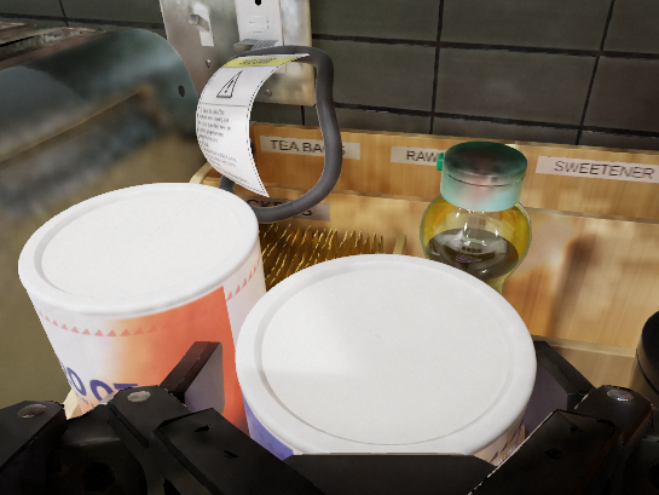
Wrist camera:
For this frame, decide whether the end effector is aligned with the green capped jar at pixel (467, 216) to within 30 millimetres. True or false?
false
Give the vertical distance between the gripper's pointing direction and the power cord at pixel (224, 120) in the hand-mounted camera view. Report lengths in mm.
79 millimetres up
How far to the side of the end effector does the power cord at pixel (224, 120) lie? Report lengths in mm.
67 millimetres to the left
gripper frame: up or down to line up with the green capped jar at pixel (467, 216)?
up
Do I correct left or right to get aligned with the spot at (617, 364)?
right
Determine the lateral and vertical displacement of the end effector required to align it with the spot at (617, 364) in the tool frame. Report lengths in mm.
111 millimetres to the right, 27 millimetres down
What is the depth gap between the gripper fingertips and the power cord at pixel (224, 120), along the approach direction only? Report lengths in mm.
~117 millimetres
